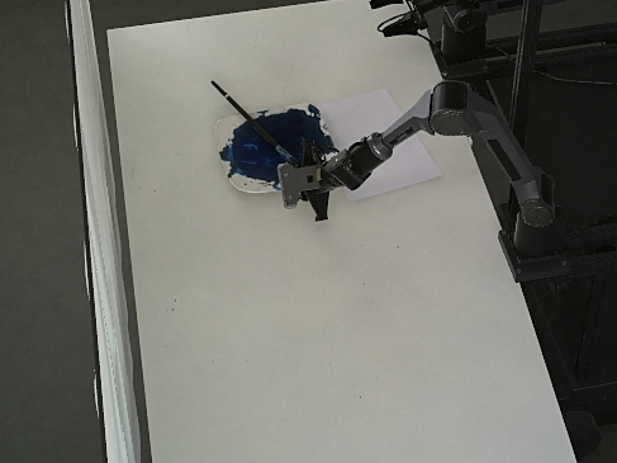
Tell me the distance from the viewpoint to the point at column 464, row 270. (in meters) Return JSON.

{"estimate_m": 3.03}

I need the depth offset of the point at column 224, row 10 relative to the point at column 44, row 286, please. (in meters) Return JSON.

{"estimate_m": 0.75}

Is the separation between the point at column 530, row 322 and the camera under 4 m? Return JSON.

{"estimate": true}

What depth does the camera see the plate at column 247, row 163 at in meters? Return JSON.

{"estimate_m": 3.22}

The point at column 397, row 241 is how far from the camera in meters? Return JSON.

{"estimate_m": 3.08}

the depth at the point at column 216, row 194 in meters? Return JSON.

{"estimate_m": 3.17}

